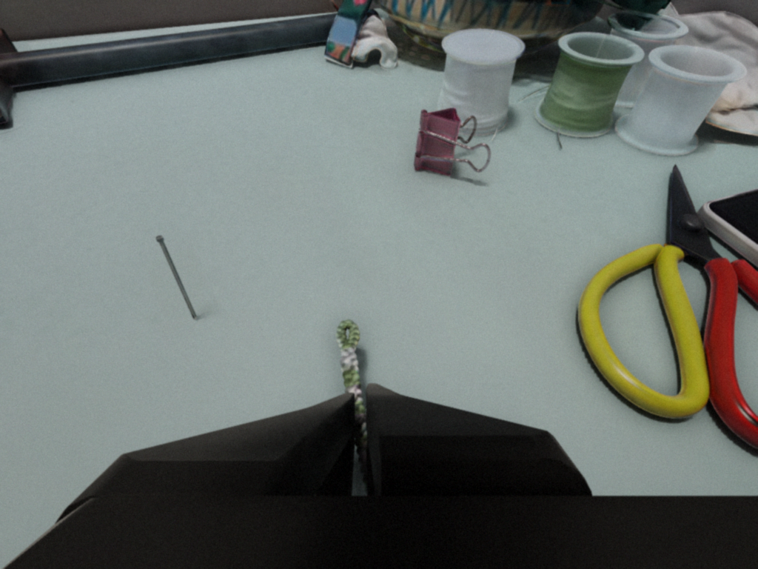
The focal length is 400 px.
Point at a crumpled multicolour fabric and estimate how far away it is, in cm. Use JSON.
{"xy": [334, 52], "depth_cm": 32.1}
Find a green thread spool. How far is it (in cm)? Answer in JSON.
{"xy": [582, 76], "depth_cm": 23.3}
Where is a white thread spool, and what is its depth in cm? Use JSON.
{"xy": [486, 54], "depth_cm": 22.5}
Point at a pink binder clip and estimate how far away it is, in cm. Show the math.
Position in the image: (445, 121)
Edge pixels: (449, 176), (458, 117)
Size in the image = √((458 - 449)² + (176 - 117)²) = 60 px
True size ≈ 3.3 cm
Distance from the camera = focal length × true size / size in the image = 400 × 3.3 / 60 = 22.0 cm
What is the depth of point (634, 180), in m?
0.226
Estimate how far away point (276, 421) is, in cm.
6.5
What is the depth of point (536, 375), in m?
0.147
